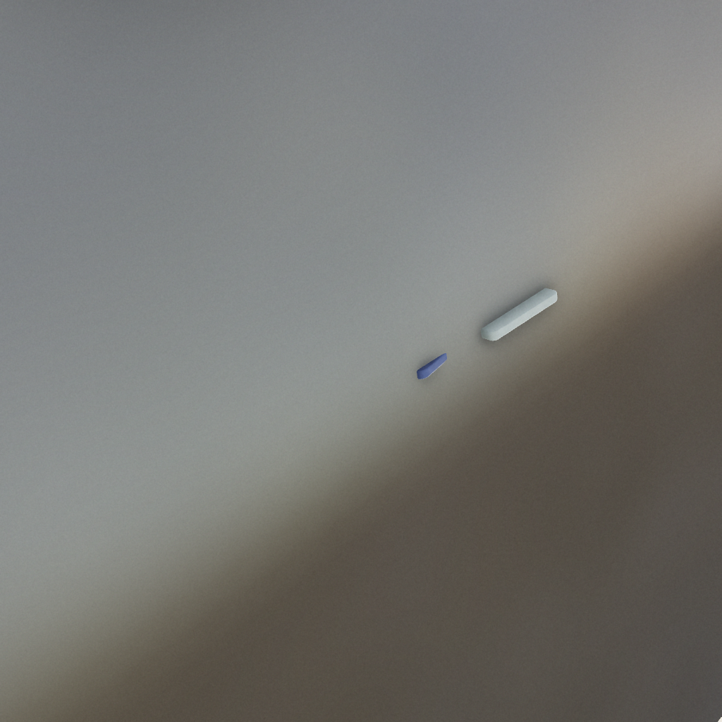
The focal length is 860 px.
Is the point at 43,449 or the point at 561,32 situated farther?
the point at 561,32

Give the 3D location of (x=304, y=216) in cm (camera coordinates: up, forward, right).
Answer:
(7.7, 45.4, -3.0)

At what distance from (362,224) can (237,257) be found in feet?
0.28

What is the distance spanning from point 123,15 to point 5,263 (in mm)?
115

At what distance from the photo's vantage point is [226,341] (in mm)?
440

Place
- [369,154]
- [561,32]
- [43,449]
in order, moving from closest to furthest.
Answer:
[43,449] → [369,154] → [561,32]

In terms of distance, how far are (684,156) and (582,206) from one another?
14.6cm

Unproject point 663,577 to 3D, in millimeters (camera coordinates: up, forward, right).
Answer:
(-224, 890, 314)

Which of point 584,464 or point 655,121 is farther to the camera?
point 584,464

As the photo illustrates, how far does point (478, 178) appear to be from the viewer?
540 millimetres

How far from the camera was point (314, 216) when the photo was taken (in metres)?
0.46

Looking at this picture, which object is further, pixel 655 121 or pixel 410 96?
pixel 655 121

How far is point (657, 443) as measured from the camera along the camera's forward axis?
2.638ft

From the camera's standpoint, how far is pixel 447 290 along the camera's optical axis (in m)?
0.55

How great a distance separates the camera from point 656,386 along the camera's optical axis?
774 millimetres

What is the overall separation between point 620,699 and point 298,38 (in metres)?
0.76

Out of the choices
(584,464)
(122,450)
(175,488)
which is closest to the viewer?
(122,450)

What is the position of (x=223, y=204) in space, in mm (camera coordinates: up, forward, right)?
(76, 418, -67)

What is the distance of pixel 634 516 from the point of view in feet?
2.65

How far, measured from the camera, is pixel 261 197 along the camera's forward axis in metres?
0.43

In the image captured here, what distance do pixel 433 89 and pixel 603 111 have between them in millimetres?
180

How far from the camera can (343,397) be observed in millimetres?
507

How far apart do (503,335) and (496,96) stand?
154mm
